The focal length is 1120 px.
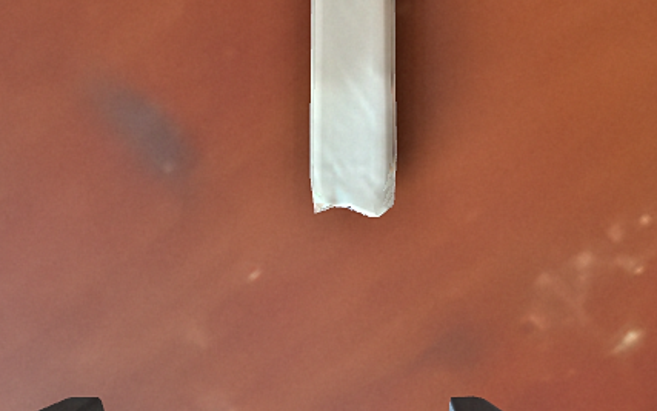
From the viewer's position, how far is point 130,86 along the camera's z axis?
13.4 centimetres

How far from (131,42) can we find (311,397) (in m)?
0.053

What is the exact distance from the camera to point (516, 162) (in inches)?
5.35

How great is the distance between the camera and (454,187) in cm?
13.7

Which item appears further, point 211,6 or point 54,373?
point 54,373

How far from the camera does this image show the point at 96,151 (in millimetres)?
137

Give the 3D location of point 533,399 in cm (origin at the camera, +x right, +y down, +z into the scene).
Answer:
(2.7, 2.6, 15.0)

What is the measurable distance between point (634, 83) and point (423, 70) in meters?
0.025

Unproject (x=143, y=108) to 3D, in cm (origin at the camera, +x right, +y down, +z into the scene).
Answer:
(-2.2, -1.1, 13.5)

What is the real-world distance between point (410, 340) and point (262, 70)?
0.134 feet

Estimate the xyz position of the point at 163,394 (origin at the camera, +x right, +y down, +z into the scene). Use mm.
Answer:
(-22, 25, 150)

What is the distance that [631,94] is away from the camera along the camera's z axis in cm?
13.2

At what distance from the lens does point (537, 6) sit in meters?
0.128

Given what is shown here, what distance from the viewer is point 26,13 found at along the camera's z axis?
13.0cm

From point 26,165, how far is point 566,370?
7.4 centimetres

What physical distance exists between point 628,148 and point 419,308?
0.033 meters

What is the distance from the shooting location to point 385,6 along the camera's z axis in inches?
4.84

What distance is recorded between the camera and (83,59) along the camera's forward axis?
13.2 cm

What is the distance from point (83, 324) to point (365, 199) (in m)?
0.042
